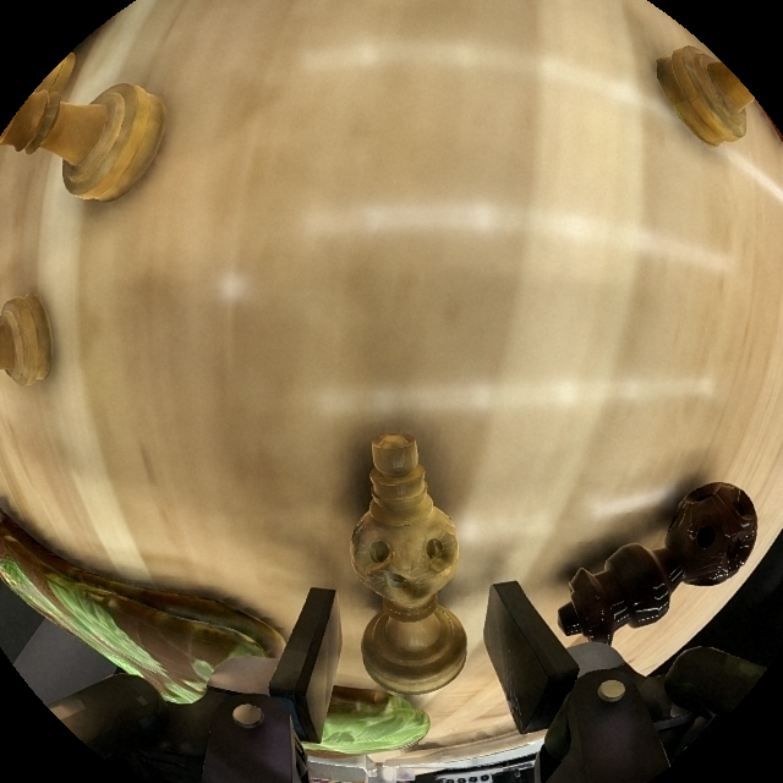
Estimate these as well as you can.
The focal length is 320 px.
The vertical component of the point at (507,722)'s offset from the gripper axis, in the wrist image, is 229 mm down.
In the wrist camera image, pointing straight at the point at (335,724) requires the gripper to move down.
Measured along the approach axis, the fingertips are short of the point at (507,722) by 95 mm.
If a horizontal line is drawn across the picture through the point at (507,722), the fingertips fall above it.
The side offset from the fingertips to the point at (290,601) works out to 39 mm to the left.
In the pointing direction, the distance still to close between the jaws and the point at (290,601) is 12 mm.
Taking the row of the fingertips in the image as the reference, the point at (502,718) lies below it.
